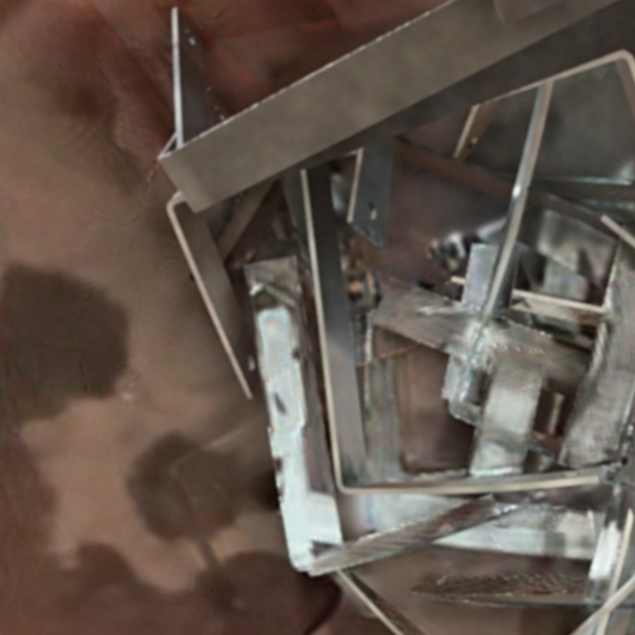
what is distance of the bracket at pixel (410, 55) to the camera It's 133 mm away.
How far away does the point at (99, 273) sit from the point where this was shot? It's roughly 224 mm from the lens.
What's the depth of the point at (4, 355) in this frame? Maybe 206 mm.
